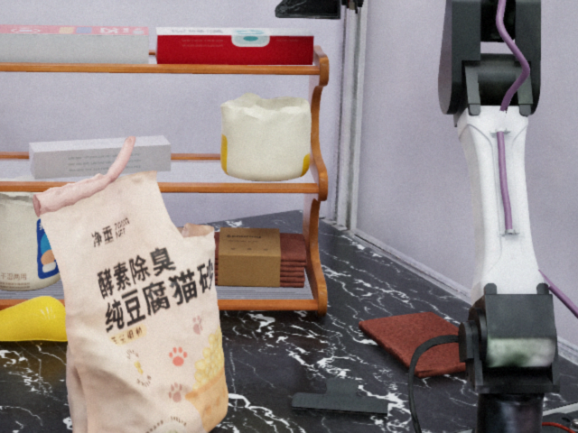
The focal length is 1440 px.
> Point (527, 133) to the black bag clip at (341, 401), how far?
Around 51 centimeters.
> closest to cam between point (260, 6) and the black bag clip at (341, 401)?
The black bag clip at (341, 401).
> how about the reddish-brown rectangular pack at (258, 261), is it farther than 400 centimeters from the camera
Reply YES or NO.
NO.
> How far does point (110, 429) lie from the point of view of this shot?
Around 130 centimeters.
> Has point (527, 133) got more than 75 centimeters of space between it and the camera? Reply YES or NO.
YES.
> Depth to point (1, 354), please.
Around 162 centimeters.
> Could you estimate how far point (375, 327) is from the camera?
Around 170 centimeters.
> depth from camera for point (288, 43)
Around 175 centimeters.
